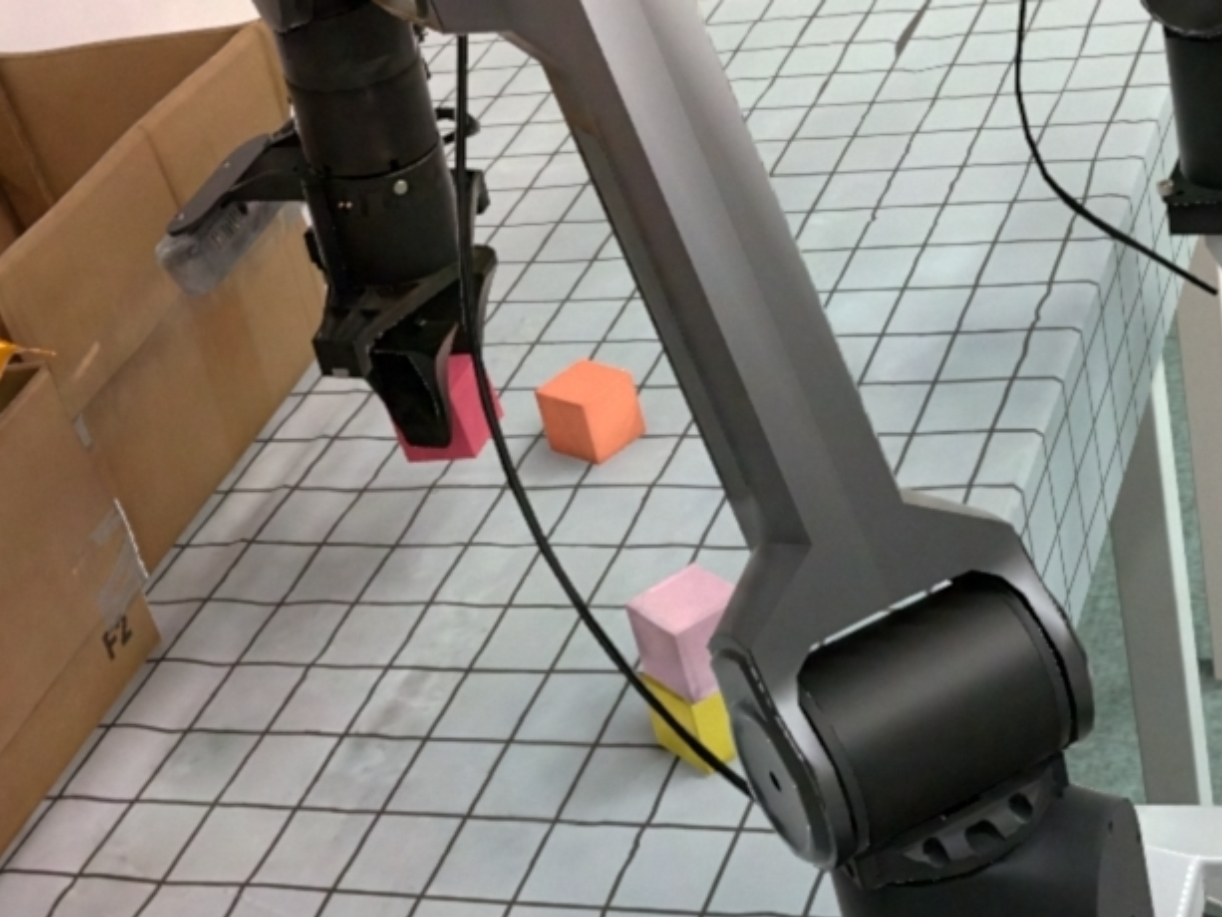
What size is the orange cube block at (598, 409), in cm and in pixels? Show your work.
Real size ≈ 4.8 cm
Edge pixels: (544, 425), (637, 399)
Size in the image = √((637 - 544)² + (425 - 399)²) = 97 px
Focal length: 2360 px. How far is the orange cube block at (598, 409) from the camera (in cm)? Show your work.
Distance from the camera = focal length · real size / size in the image = 2360 · 4.8 / 97 = 116.8 cm
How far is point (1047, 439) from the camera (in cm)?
112.1
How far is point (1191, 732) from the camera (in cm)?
180.6
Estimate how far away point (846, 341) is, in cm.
121.7
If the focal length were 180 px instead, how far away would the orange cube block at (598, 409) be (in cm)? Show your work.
Distance from the camera = focal length · real size / size in the image = 180 · 4.8 / 97 = 8.9 cm
